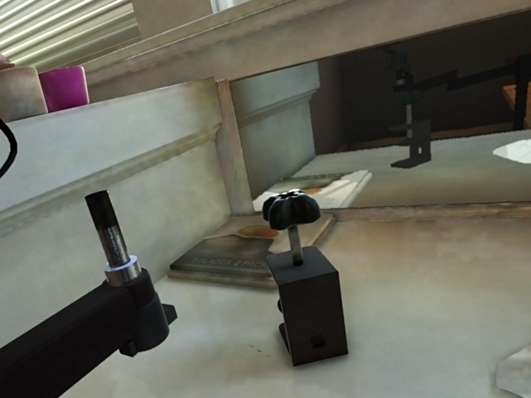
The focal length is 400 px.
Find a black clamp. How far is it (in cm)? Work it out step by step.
Position in the image: (308, 335)
Edge pixels: (287, 192), (320, 360)
Span in the image = √((320 − 287)² + (360 − 192)²) = 171 px
Actual span ≈ 12.9 cm
Depth = focal length × actual span ÷ span in the image = 400 × 12.9 ÷ 171 = 30.2 cm
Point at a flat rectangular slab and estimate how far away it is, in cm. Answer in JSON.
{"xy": [192, 277], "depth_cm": 47.5}
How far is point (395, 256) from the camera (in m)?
0.420
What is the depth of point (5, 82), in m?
0.329
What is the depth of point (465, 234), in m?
0.429
